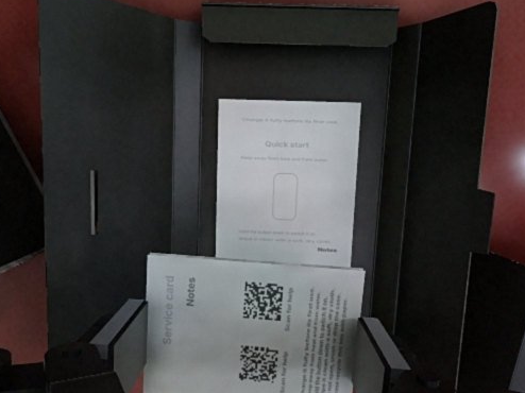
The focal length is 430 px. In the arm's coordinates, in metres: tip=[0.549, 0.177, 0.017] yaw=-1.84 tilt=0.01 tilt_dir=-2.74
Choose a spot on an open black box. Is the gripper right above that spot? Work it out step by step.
Open black box: at (418, 174)
Spot straight below the gripper: (255, 269)
Gap right in the picture ~ 0.074 m
Gap up in the picture ~ 0.056 m
Picture right, in the arm's axes = (cos(yaw), sin(yaw)) = (cos(-1.84), sin(-1.84)) = (-0.266, -0.964)
Picture up, in the arm's axes = (-sin(yaw), cos(yaw)) = (0.964, -0.266)
Move = gap right * picture right + gap up * picture up = 0.074 * (-0.266, -0.964) + 0.056 * (0.964, -0.266) = (0.034, -0.086) m
Target = tip + move = (0.549, 0.177) + (0.034, -0.086) = (0.583, 0.091) m
Distance to move = sqrt(0.034**2 + (-0.086)**2) = 0.092 m
Lined up (within 0.02 m)? 0.092 >= 0.02, so no
